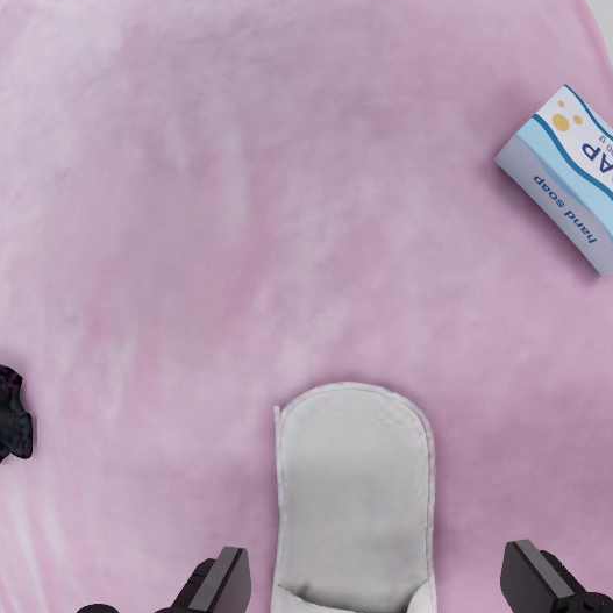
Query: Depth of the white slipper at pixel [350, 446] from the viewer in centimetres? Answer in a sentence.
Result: The estimated depth of the white slipper at pixel [350, 446] from the camera is 19.6 centimeters.
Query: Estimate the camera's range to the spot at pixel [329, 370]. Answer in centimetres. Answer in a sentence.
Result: The spot at pixel [329, 370] is at a depth of 20.5 centimeters.
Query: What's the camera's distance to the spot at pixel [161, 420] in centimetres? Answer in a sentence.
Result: Looking through the camera, the spot at pixel [161, 420] is about 21.3 centimeters away.
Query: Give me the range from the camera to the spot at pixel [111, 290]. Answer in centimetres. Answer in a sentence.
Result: The spot at pixel [111, 290] sits 22.1 centimeters from the camera.
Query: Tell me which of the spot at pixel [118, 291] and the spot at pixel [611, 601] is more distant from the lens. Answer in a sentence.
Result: Checking the spot at pixel [118, 291] against the spot at pixel [611, 601], the farther from the camera turns out to be the spot at pixel [118, 291].
